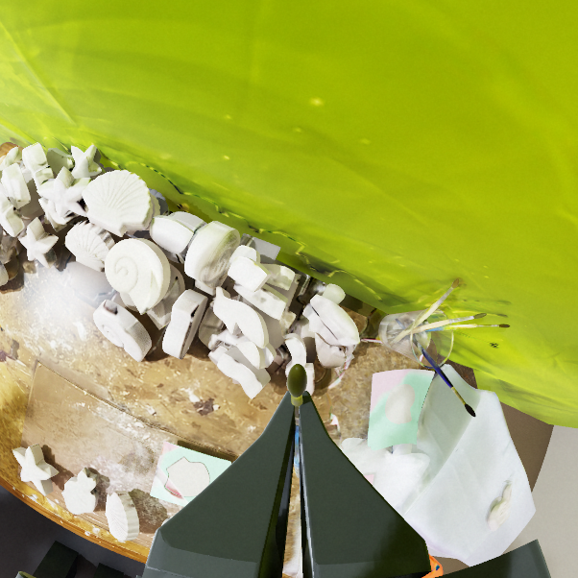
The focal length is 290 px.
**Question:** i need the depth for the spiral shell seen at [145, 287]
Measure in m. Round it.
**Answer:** Along the camera's viewing axis, the spiral shell seen at [145, 287] is 0.26 metres out.

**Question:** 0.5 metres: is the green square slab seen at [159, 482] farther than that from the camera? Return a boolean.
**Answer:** False

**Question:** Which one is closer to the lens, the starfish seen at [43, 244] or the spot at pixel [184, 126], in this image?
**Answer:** Between the starfish seen at [43, 244] and the spot at pixel [184, 126], the one that comes first in depth is the spot at pixel [184, 126].

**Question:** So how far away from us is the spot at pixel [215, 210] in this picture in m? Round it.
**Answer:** The spot at pixel [215, 210] sits 0.31 metres from the camera.

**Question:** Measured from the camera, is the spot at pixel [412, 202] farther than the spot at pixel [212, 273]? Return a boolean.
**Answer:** False

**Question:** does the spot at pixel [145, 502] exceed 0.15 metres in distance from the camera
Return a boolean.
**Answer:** True

